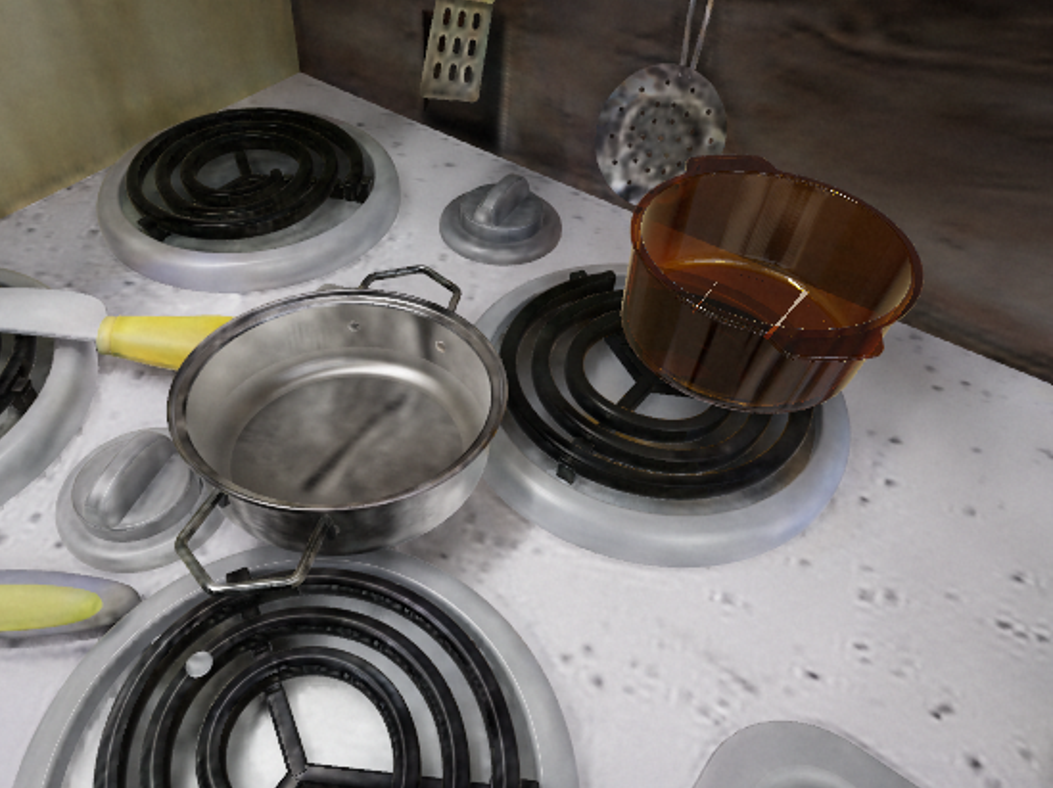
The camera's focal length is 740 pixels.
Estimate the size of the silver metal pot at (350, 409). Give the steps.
Actual size ≈ 9.4 cm
Edges: (200, 477), (499, 356)
Size in pixels = √((499 - 200)² + (477 - 356)²) = 323 px
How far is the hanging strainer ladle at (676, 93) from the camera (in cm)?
29.0
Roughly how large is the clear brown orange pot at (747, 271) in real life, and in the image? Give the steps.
Actual size ≈ 7.6 cm
Edges: (631, 238), (882, 339)
Size in pixels = √((882 - 631)² + (339 - 238)²) = 271 px
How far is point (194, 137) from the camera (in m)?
0.344
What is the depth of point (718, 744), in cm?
18.9
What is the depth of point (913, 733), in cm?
19.1
